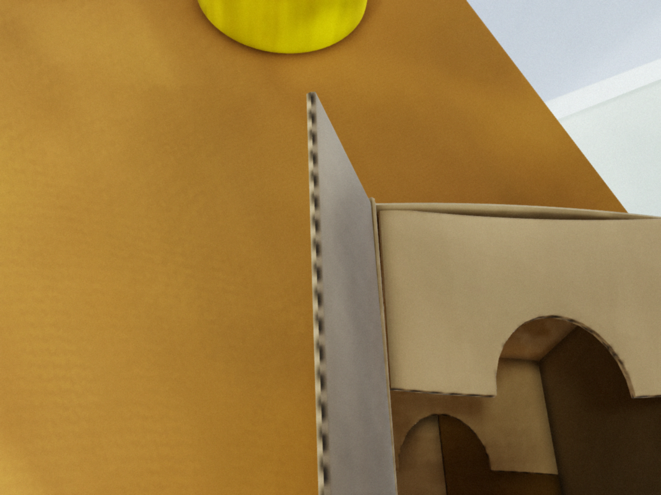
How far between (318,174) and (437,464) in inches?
8.05

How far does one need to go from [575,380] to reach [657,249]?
101 millimetres

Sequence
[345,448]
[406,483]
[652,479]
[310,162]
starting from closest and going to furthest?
1. [345,448]
2. [310,162]
3. [652,479]
4. [406,483]

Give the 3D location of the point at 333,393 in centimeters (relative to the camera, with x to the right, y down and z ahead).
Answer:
(0.1, 3.0, 15.1)

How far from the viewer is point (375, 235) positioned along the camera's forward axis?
22.4 cm

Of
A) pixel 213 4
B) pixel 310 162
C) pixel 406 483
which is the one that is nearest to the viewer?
pixel 310 162

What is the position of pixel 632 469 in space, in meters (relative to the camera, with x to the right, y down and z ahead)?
(0.112, 0.082, 0.273)

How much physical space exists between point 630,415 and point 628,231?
0.078 meters

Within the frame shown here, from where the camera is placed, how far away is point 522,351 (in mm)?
351

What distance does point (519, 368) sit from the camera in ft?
1.169

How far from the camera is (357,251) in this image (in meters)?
0.197

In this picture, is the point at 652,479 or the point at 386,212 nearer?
the point at 386,212

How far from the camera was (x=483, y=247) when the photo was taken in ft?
0.758

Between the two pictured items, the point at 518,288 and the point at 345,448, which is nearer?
the point at 345,448

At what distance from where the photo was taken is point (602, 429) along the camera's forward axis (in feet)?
0.971

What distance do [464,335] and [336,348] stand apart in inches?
2.73

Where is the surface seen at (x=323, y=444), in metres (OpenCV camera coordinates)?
(-0.001, 0.038, 0.142)

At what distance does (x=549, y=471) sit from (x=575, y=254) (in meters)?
0.142

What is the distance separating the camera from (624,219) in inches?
9.63

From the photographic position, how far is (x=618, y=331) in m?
0.222

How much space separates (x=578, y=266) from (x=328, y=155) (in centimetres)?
9.6

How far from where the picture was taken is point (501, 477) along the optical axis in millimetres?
332
